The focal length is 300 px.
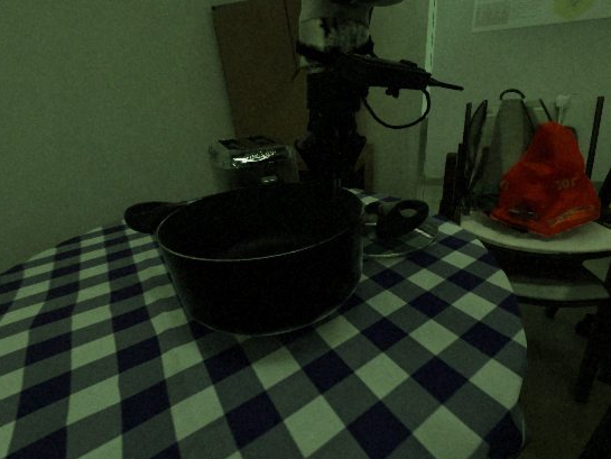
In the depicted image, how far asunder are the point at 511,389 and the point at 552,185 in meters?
0.974

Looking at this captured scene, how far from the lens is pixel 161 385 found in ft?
1.125

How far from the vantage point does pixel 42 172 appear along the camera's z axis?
0.758 meters

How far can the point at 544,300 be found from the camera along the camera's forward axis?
85.3cm

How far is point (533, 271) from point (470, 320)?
0.888 m

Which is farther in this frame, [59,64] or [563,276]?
[563,276]

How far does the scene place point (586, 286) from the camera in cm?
82.1

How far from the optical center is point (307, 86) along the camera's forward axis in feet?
1.287

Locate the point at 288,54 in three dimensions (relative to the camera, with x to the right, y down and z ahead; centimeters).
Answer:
(-5.1, -62.2, 109.7)

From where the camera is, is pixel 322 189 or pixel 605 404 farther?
pixel 605 404

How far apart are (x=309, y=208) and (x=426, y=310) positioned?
233mm

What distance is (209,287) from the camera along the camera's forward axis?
293mm

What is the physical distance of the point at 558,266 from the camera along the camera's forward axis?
39.56 inches

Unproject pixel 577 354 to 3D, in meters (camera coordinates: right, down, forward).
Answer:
(1.088, 0.497, 1.102)

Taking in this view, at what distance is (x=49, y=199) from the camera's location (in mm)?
777

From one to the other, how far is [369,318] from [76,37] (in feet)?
3.122

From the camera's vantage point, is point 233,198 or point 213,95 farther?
point 213,95
